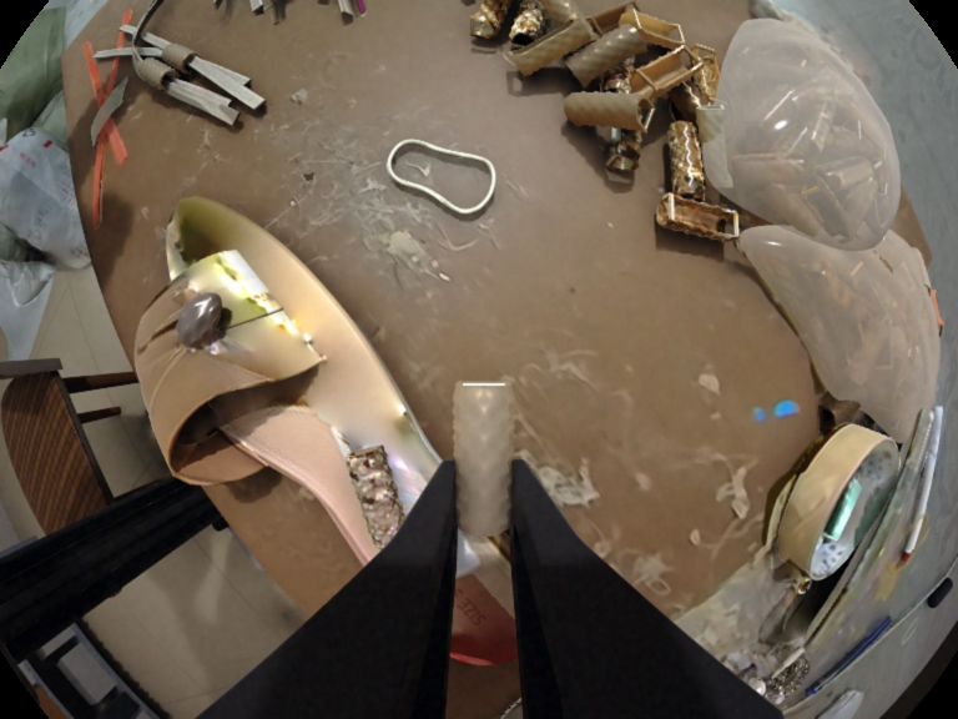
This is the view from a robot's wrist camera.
Looking down the gripper's axis, how far ahead of the tips is the beige sandal seen at <197, 336>? -> around 1.0 inches
In the wrist camera image, what side-to-side and up-down translation aligns the tool tip with the buckle seen at <669, 68>? -> right: 3.2 inches; up: 4.7 inches
distance left right from fingers to the beige sandal seen at <197, 336>? -> left: 3.6 inches
How far do you have to raise or lower the gripper, in its own frame, to point straight at the beige sandal seen at <197, 336>? -> up: 1.0 inches
How far does the TCP still need to travel forward to reach the level of the buckle seen at <669, 68>? -> around 4.0 inches
